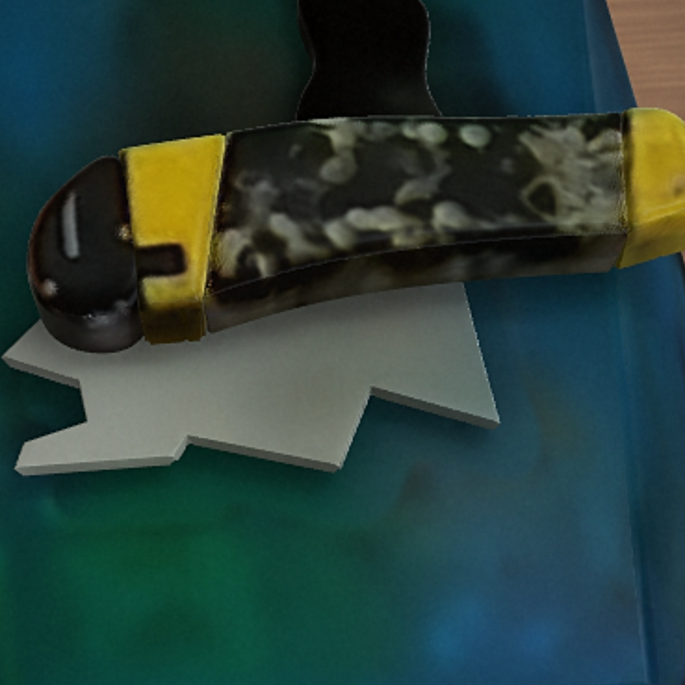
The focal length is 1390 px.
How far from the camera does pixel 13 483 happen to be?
0.906 feet

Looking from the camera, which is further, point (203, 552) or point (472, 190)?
point (472, 190)

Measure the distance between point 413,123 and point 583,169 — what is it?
0.038m

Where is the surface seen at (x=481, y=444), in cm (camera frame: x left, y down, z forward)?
(-2.8, 2.1, 28.9)

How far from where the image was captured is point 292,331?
11.51 inches

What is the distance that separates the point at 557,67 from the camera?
0.350 metres

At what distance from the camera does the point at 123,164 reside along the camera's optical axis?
0.288m

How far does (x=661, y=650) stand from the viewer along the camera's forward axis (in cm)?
27.3

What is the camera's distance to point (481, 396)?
28.7 cm

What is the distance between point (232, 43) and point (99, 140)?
4.5cm

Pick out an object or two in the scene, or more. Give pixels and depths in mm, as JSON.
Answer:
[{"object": "jagged light-grey scrap", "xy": [310, 403], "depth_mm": 283}]

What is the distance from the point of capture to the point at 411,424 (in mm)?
290

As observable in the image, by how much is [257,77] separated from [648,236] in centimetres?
10.4

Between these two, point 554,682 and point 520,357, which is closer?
point 554,682

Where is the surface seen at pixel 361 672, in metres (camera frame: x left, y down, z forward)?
(-0.003, 0.061, 0.261)

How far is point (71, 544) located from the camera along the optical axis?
27.0 cm

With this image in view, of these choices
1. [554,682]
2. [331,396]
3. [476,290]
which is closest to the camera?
[554,682]
